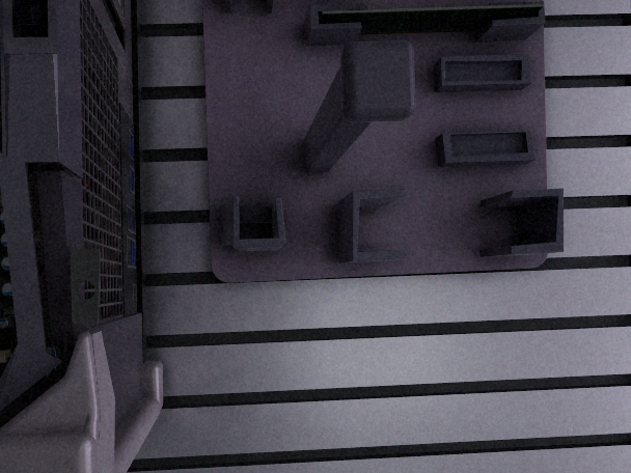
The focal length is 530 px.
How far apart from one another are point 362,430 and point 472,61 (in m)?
0.247

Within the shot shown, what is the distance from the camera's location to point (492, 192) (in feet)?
1.212

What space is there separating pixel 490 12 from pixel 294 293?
208 mm

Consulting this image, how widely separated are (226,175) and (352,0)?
13.9 centimetres

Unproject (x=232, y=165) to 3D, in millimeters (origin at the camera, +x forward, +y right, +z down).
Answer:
(344, -54, -45)

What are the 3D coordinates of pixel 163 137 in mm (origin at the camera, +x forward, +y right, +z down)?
(343, -99, -64)

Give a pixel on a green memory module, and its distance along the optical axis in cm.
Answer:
(432, 24), 35.7 cm

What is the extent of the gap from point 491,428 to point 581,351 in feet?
0.264

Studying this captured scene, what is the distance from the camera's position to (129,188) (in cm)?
29.7

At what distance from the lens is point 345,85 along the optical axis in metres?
0.218

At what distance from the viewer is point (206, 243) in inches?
13.46

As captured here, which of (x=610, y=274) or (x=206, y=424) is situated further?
(x=610, y=274)

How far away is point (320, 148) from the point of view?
0.956ft

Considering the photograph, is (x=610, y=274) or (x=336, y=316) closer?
(x=336, y=316)

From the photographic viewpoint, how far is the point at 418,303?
361mm

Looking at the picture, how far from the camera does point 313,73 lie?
1.173 ft

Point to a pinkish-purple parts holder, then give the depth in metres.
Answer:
[437, 185], 0.364 metres

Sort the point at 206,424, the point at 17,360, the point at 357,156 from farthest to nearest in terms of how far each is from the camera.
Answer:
the point at 357,156 → the point at 206,424 → the point at 17,360

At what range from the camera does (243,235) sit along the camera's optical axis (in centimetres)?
34.2
